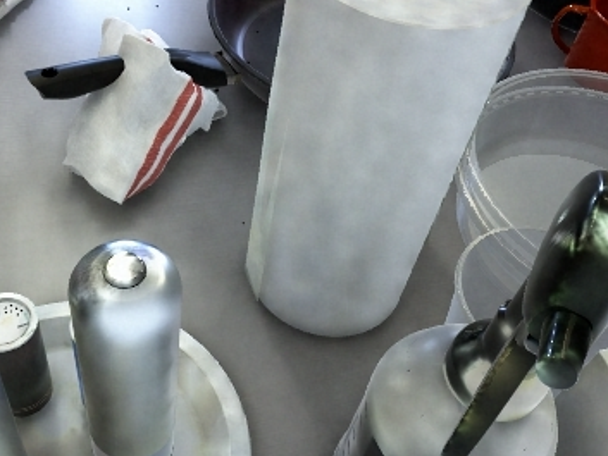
Query: The crumpled white towel at (140, 128) — depth? (in cm) Spell it out.
Result: Sixty centimetres.
Query: The spot at pixel (541, 255) — depth? (in cm) Spell it out.
Result: Twenty-six centimetres.
Query: The white paper towel roll at (417, 19) — depth? (in cm) Spell it out.
Result: Thirty-five centimetres.
Query: The spot at pixel (309, 159) — depth? (in cm) Spell it out.
Result: Forty-three centimetres.
Query: The spot at pixel (228, 272) — depth? (in cm) Spell it out.
Result: Fifty-eight centimetres.
Query: The spot at pixel (378, 339) — depth? (in cm) Spell it out.
Result: Fifty-six centimetres.
